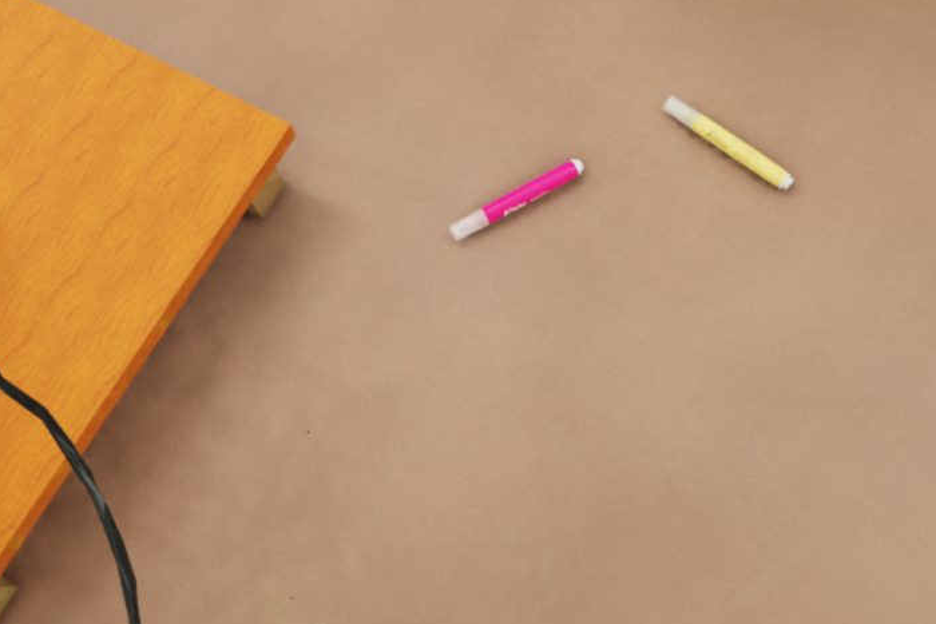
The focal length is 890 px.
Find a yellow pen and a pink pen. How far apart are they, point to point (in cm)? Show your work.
Yellow pen: at (716, 132), depth ~ 81.3 cm
Pink pen: at (536, 190), depth ~ 80.3 cm
Difference in the image plane ~ 17.2 cm
Depth difference = 81.3 - 80.3 = 1.0 cm
Total distance = sqrt(difference in the image plane**2 + depth difference**2) = sqrt(17.2**2 + 1.0**2) = 17.2 cm
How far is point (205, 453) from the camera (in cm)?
75.2
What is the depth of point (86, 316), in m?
0.692
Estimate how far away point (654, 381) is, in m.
0.754
